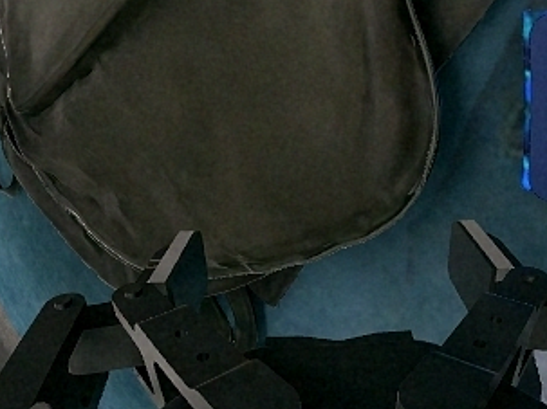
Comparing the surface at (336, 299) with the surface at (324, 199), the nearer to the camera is the surface at (324, 199).
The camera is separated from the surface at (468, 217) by 7.0 in.
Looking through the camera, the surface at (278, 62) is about 6.3 in away.
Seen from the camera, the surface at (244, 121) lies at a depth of 7.0 in.
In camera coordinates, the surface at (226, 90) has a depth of 7.0 in.
